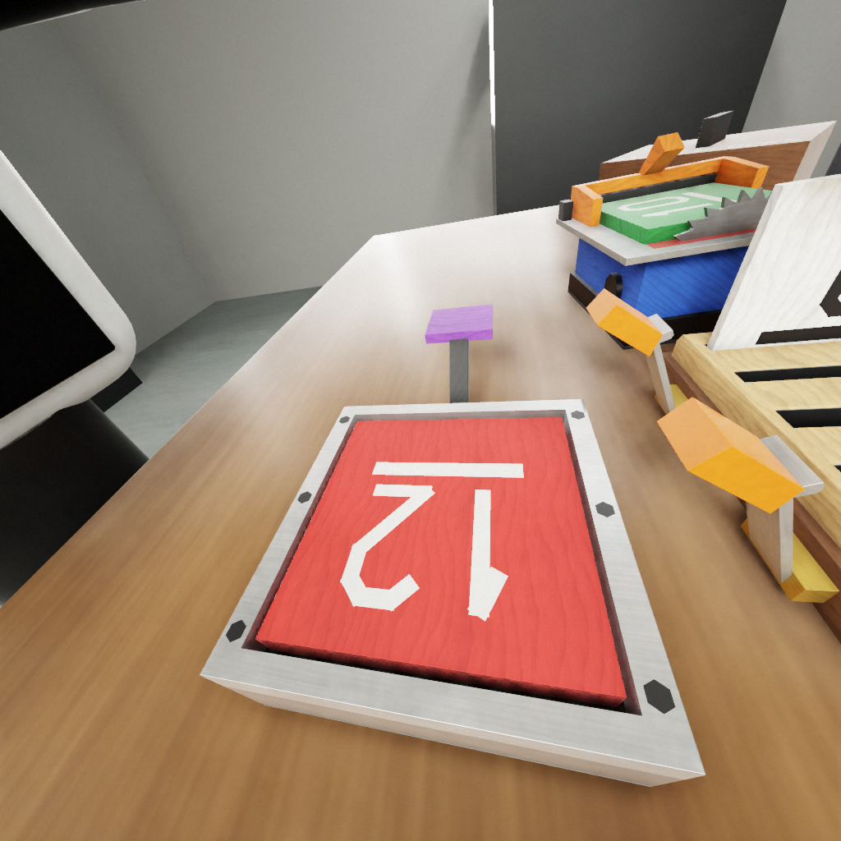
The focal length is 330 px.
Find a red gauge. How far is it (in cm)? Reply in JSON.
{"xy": [512, 590], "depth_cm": 11.0}
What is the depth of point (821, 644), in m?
0.118
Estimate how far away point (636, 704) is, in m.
0.085
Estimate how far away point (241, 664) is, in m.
0.104
